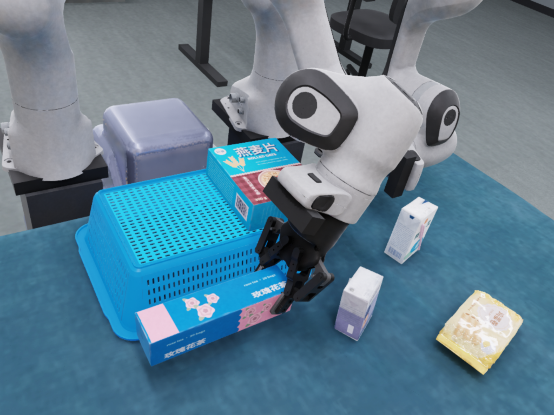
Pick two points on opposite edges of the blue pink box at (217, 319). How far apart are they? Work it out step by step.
Physical size ≈ 7.0 cm
Edge pixels: (205, 289), (224, 337)
Apparent size = √((224 - 205)² + (337 - 289)²) = 52 px
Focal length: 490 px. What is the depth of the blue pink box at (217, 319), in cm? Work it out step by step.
Depth = focal length · physical size / apparent size = 490 · 7.0 / 52 = 66.0 cm
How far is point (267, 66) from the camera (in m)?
1.082
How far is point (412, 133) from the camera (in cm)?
59.8
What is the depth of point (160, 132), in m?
1.100
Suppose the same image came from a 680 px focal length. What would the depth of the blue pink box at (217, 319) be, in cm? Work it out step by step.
Depth = focal length · physical size / apparent size = 680 · 7.0 / 52 = 91.5 cm
